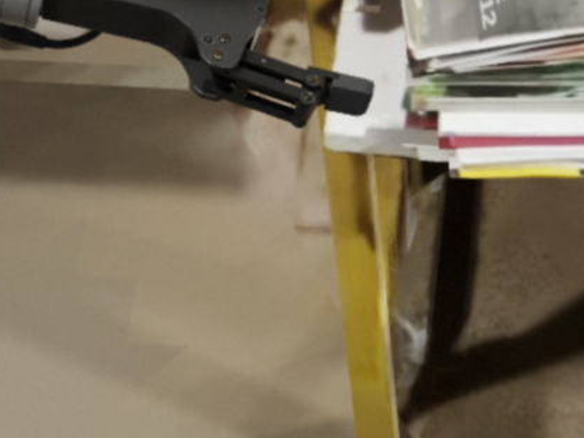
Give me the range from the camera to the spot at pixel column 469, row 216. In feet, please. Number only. 8.4
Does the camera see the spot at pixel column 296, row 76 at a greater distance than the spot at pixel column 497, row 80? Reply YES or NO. NO
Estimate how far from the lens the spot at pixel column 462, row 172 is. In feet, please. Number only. 5.8
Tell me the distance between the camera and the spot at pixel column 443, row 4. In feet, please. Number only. 5.6
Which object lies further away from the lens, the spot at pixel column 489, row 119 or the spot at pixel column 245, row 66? spot at pixel column 489, row 119
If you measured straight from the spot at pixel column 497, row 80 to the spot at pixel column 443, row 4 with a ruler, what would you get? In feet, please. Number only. 0.2
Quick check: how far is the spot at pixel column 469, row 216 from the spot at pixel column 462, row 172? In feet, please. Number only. 2.6
